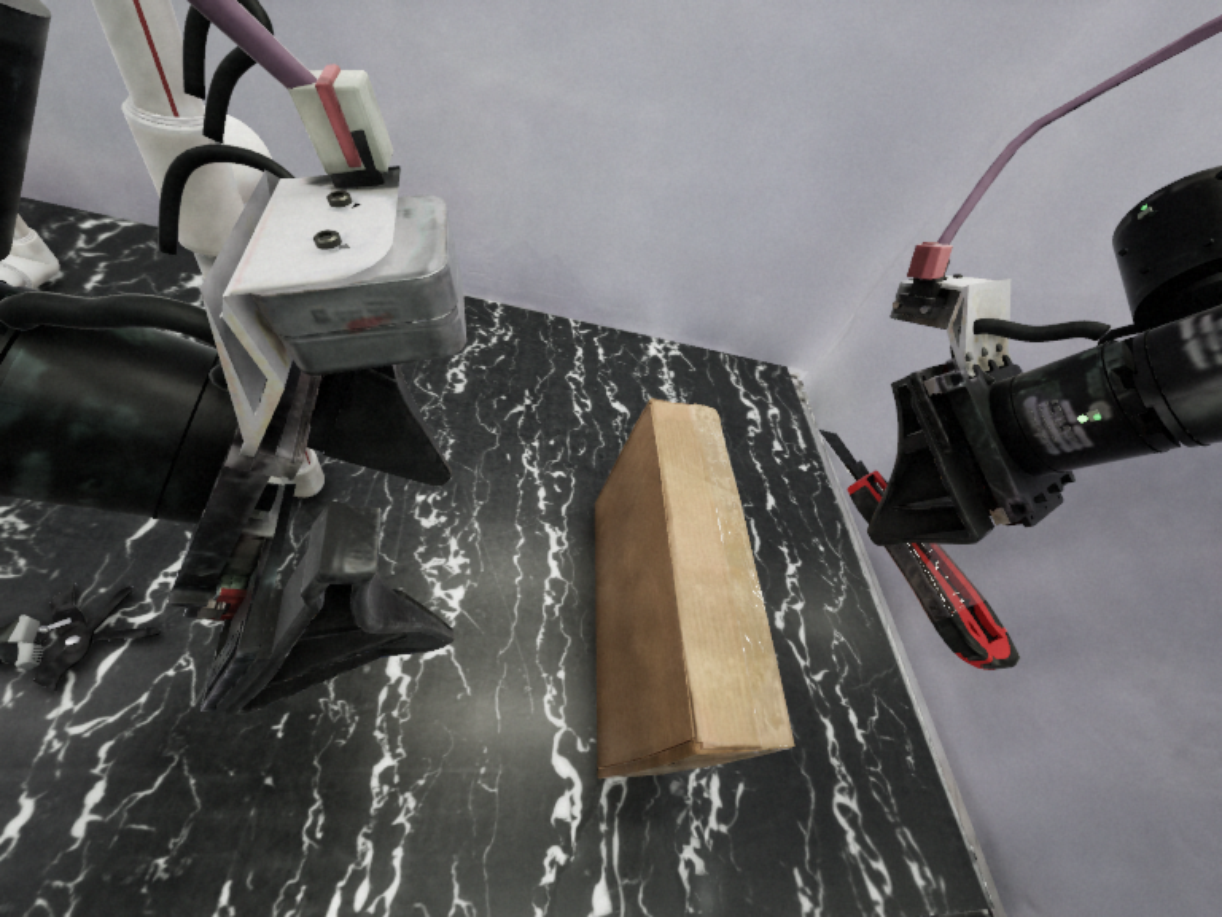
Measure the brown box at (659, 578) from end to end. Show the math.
Physical size ≈ 26.3 cm
Edge pixels: (630, 433), (697, 768)
Size in pixels = √((697 − 630)² + (768 − 433)²) = 342 px
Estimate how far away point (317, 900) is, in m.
0.303
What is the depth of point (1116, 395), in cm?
21.2
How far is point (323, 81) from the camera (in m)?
0.102
